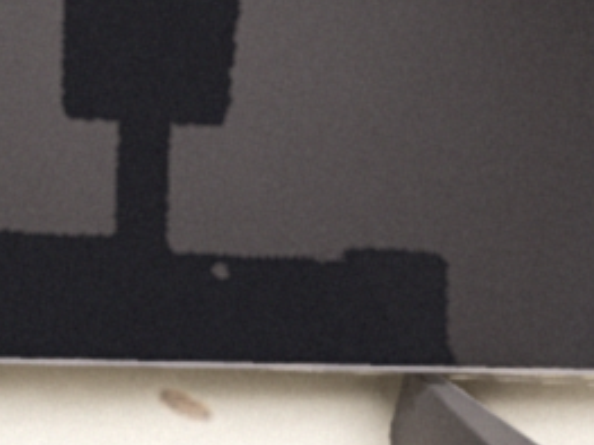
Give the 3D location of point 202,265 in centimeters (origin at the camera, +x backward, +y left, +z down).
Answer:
(-9.8, 1.2, 0.5)

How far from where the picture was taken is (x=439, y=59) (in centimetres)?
9.8

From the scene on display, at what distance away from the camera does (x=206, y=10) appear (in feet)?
0.301

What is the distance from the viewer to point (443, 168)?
10.1 centimetres

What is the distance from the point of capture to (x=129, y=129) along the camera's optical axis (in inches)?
3.67

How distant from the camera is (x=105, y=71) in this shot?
3.59 inches

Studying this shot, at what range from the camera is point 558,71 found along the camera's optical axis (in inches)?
3.97

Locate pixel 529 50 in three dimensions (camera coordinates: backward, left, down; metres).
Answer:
(-0.100, -0.026, -0.020)

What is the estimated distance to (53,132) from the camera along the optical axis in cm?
9.2

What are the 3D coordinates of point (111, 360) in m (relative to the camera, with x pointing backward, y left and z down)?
(-0.099, 0.024, 0.017)

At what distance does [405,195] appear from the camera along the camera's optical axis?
101mm

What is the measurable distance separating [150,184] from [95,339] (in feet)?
0.069

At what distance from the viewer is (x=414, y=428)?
0.377 ft

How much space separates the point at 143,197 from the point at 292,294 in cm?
2.2
